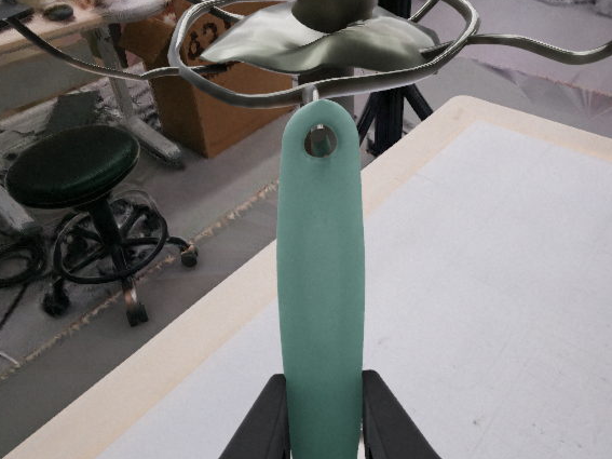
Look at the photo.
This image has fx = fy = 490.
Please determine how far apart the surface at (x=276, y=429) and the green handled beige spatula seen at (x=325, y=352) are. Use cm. 2.0
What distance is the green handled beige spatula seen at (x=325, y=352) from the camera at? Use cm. 9.8
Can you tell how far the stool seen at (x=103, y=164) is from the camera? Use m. 1.180
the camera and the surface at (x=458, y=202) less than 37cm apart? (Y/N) N.
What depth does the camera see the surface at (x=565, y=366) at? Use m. 0.491
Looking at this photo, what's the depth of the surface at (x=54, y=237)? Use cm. 164.1
